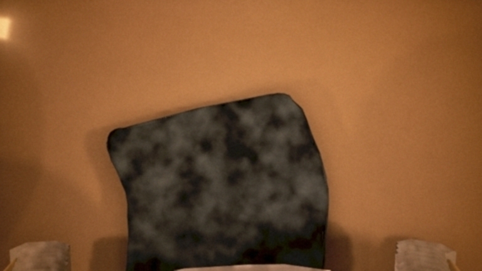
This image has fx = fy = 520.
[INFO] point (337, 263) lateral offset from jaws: 3.9 cm right
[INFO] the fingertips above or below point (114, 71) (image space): below
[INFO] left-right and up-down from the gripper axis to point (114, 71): 4.9 cm left, 5.7 cm up
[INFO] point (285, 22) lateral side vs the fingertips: right
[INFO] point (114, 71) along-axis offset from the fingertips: 5.1 cm
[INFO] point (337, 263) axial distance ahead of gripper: 2.4 cm
